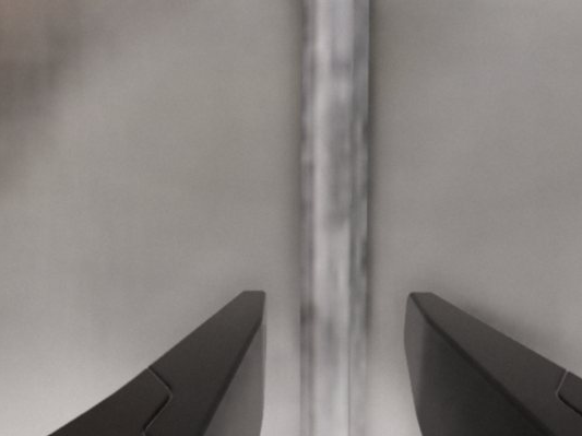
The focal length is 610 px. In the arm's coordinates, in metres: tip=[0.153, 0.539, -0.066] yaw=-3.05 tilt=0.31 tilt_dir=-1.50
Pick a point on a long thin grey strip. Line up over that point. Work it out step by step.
Long thin grey strip: pixel (345, 58)
Spot straight below the gripper: (333, 315)
Gap right in the image ≈ 0.001 m
Gap up in the image ≈ 0.046 m
Image right, in the arm's axes = (cos(yaw), sin(yaw)) = (cos(-3.05), sin(-3.05)) = (-0.996, -0.091)
Image up, in the arm's axes = (-sin(yaw), cos(yaw)) = (0.091, -0.996)
Move = gap right × image right + gap up × image up = 0.001 × (-0.996, -0.091) + 0.046 × (0.091, -0.996) = (0.003, -0.046) m
Goal = tip + move = (0.153, 0.539) + (0.003, -0.046) = (0.156, 0.493) m
Distance to move = √(0.003² + (-0.046)²) = 0.046 m
Lined up before the move (within 0.02 m)? 0.046 ≥ 0.02, so no
